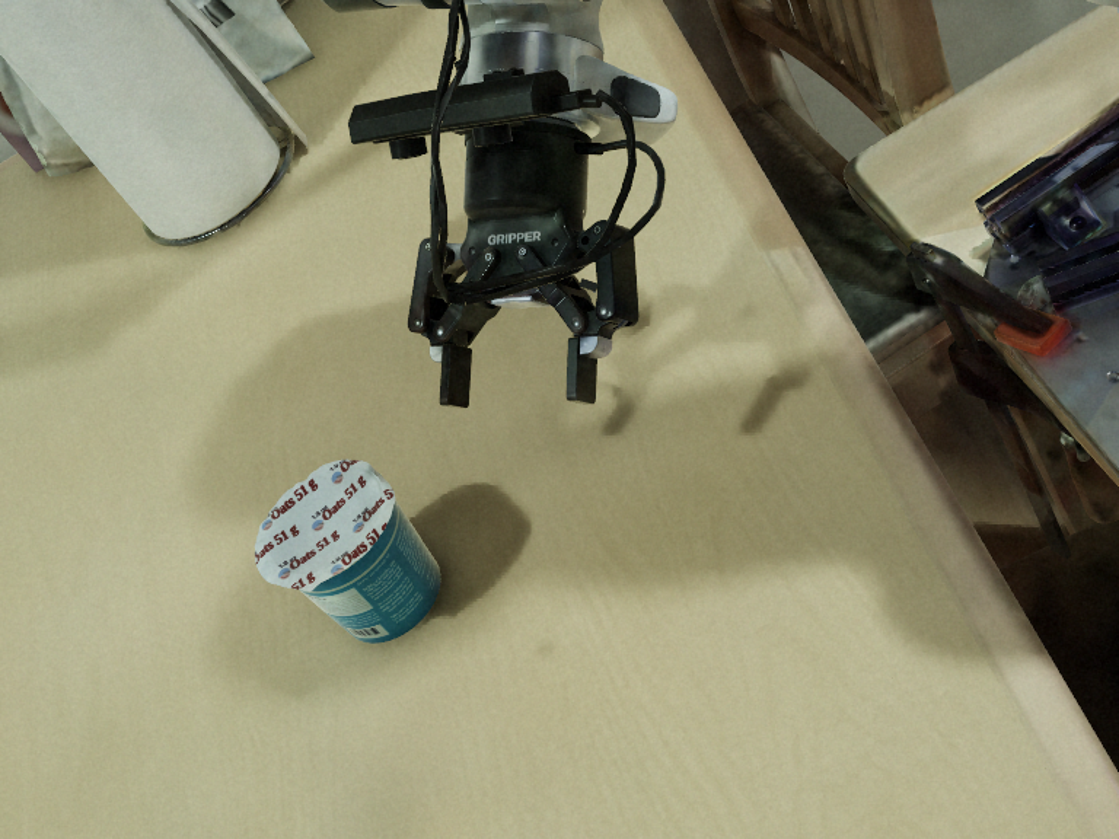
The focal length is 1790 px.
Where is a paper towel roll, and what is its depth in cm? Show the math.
Pixel: (210, 152)
Opposite edges: (76, 144), (214, 26)
Span in the image = √((214 − 76)² + (144 − 26)²) = 182 px
True span ≈ 14.9 cm
Depth = focal length × true span / span in the image = 1790 × 14.9 / 182 = 146.5 cm
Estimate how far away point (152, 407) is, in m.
1.414
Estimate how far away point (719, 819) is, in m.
0.941
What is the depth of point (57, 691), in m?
1.245
